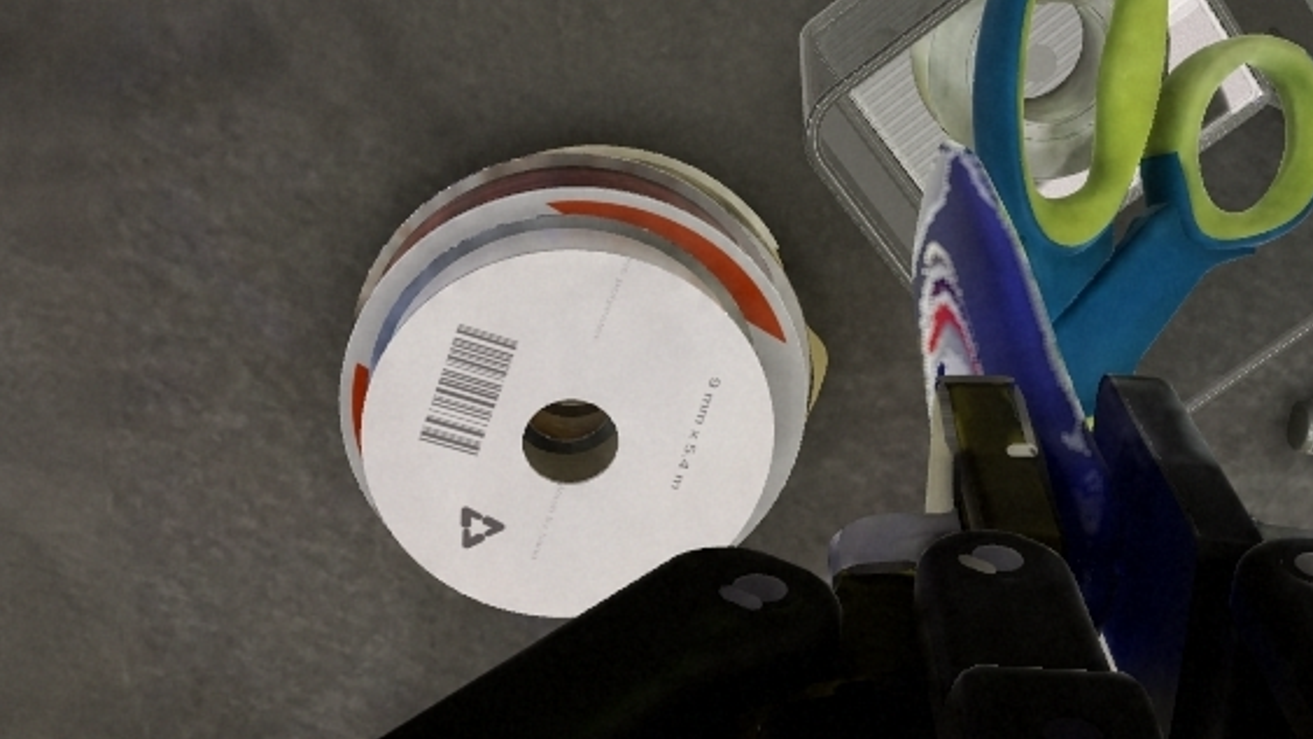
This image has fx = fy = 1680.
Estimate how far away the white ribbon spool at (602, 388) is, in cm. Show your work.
True span ≈ 8.3 cm
Opposite edges: (373, 496), (745, 322)
Apparent span = sqrt((745 - 373)^2 + (496 - 322)^2) = 411 px
Depth = focal length * true span / apparent span = 1680 * 8.3 / 411 = 33.9 cm
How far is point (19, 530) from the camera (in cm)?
40.4
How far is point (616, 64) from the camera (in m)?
0.374
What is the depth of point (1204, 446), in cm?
15.3
